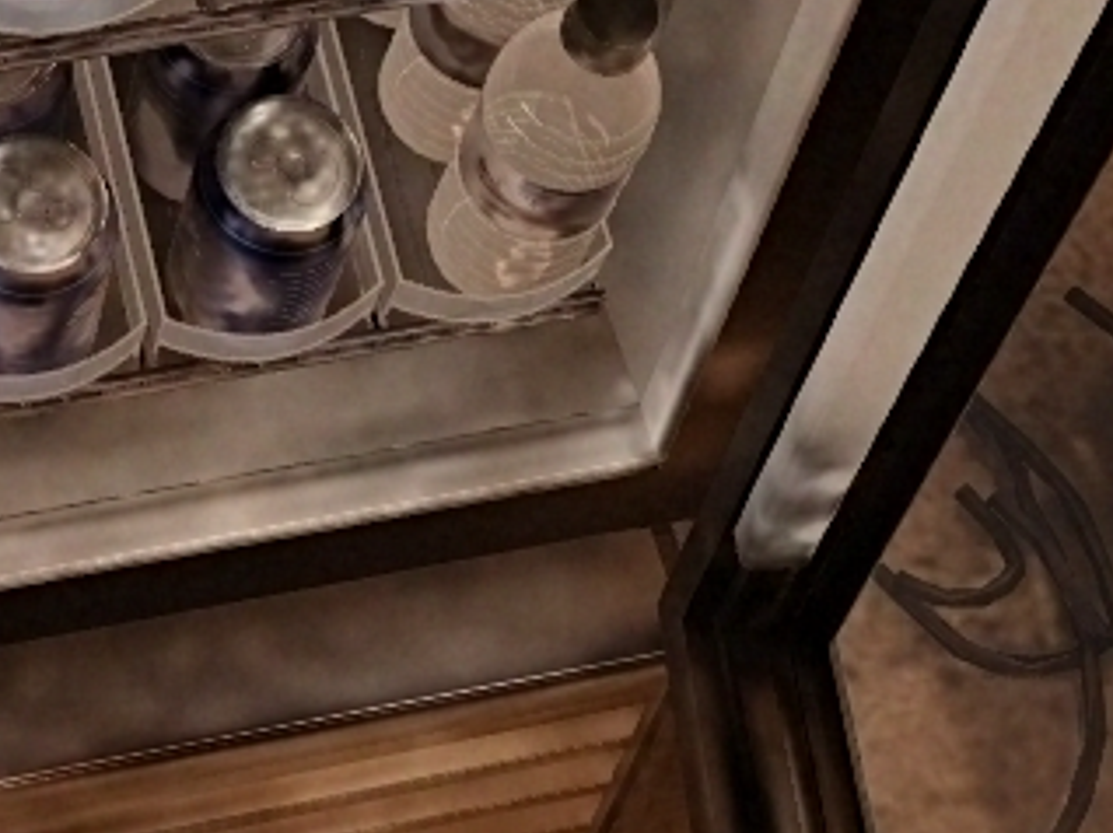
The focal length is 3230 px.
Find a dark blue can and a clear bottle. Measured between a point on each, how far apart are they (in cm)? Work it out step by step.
Dark blue can: pixel (260, 204), depth ≈ 117.4 cm
Clear bottle: pixel (526, 204), depth ≈ 120.4 cm
Difference across the image ≈ 9.9 cm
Depth difference = 120.4 - 117.4 = 3.0 cm
Total distance = sqrt(difference across the image^2 + depth difference^2) = sqrt(9.9^2 + 3.0^2) = 10.3 cm
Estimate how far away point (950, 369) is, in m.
1.099
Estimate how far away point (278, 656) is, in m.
1.320
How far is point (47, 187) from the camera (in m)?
1.166
